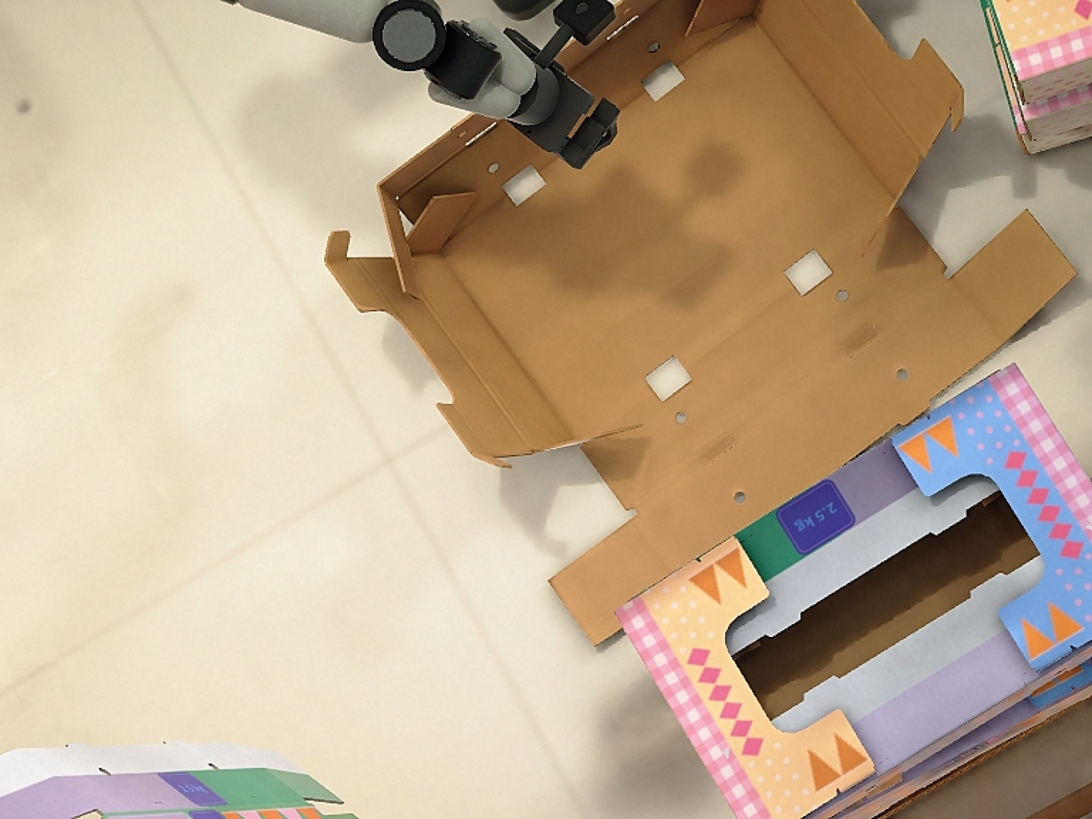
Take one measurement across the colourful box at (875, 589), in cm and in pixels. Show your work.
Actual size: about 25.8 cm
Endpoints: (811, 486), (965, 733)
Size in pixels = sqrt((965 - 811)^2 + (733 - 486)^2) = 291 px
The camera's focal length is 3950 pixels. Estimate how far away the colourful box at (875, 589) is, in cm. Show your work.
Distance = focal length * actual size / size in pixels = 3950 * 25.8 / 291 = 350.2 cm
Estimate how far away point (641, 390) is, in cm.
388.4
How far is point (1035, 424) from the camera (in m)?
3.48
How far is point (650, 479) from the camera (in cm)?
386.8
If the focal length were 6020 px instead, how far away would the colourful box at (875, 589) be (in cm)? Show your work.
Distance = focal length * actual size / size in pixels = 6020 * 25.8 / 291 = 533.7 cm
